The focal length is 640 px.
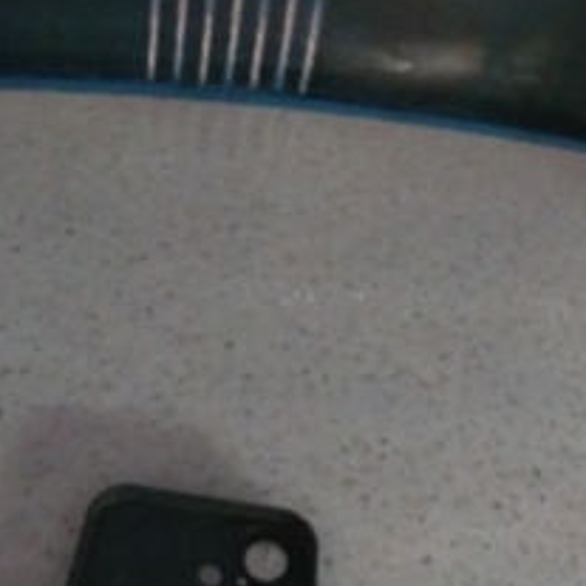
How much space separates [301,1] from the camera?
0.40 meters

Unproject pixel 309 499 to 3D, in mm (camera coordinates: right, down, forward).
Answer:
(8, 72, 215)

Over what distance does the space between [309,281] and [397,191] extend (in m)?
0.10

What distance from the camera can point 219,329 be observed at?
0.856ft

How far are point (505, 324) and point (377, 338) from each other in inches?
2.84

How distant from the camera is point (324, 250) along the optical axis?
0.31m

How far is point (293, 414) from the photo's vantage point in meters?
0.24

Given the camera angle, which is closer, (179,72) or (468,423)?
(468,423)

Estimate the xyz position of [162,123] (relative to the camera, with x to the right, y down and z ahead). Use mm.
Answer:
(-77, -102, 367)

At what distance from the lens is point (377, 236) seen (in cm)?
32.9

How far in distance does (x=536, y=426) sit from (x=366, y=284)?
10.3cm

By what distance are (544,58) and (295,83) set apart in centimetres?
20.2

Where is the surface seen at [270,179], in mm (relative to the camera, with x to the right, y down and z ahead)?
(-12, -62, 345)

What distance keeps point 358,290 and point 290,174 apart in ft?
0.30

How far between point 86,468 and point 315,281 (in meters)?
0.14

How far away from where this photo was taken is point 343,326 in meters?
0.28

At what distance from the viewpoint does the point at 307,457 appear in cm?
22.7

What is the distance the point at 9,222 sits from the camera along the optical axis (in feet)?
0.91

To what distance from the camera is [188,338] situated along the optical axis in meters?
0.25
